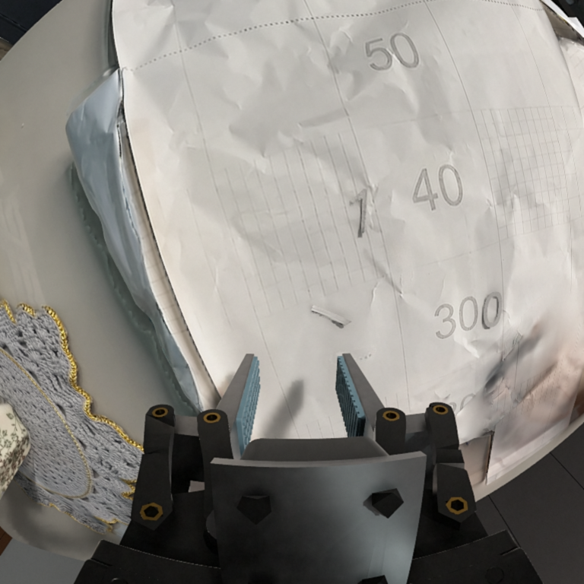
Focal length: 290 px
Query: Fingertips to the spot at pixel [299, 352]: how far?
1) 4.4 centimetres 2) 8.2 centimetres 3) 15.3 centimetres 4) 2.4 centimetres
Result: 1) 4.4 centimetres
Query: how far left right up down to get on the spot at pixel [42, 355]
1) right by 25.8 centimetres / up by 2.9 centimetres 2) right by 25.8 centimetres / down by 2.9 centimetres 3) left by 25.8 centimetres / up by 2.9 centimetres 4) left by 25.8 centimetres / down by 2.9 centimetres
Result: 4) left by 25.8 centimetres / down by 2.9 centimetres
Query: Compute the x-y correction (end-effector frame, no approach) needed to point the gripper at the spot at pixel [385, 2].
1) left by 7.0 centimetres / up by 27.2 centimetres 2) left by 7.0 centimetres / down by 27.2 centimetres 3) right by 7.0 centimetres / up by 27.2 centimetres 4) right by 7.0 centimetres / down by 27.2 centimetres
Result: 3) right by 7.0 centimetres / up by 27.2 centimetres
Query: depth from camera for the spot at pixel [42, 355]
1) 5.1 centimetres 2) 21.6 centimetres 3) 10.5 centimetres
Result: 2) 21.6 centimetres
Query: How far ahead of the fingertips, in the direction they point, is the spot at pixel [385, 2]?
1) 5.1 centimetres 2) 7.3 centimetres 3) 2.6 centimetres 4) 3.6 centimetres
Result: 4) 3.6 centimetres
